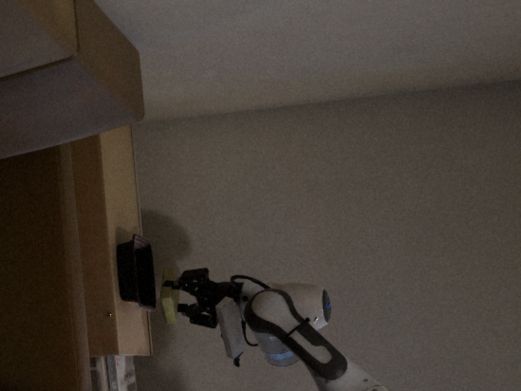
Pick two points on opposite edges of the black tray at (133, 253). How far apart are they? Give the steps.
Real size ≈ 14.2 cm
Edge pixels: (132, 236), (138, 305)
Size in the image = √((138 − 132)² + (305 − 236)²) = 69 px
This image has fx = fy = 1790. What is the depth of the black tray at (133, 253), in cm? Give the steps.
Distance from the camera = focal length × real size ÷ size in the image = 1790 × 14.2 ÷ 69 = 368.4 cm
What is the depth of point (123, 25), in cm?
317.7
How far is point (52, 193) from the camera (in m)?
3.367
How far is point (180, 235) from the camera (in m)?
4.027
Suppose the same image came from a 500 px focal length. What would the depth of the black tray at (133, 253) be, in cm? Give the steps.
Distance from the camera = focal length × real size ÷ size in the image = 500 × 14.2 ÷ 69 = 102.9 cm
